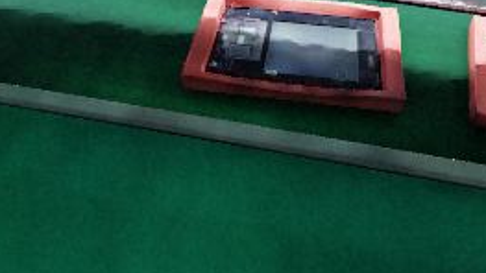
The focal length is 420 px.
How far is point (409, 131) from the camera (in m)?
0.60
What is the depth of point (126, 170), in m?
0.55
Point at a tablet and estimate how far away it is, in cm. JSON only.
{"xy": [305, 37], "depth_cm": 69.8}
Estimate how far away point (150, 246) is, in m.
0.48
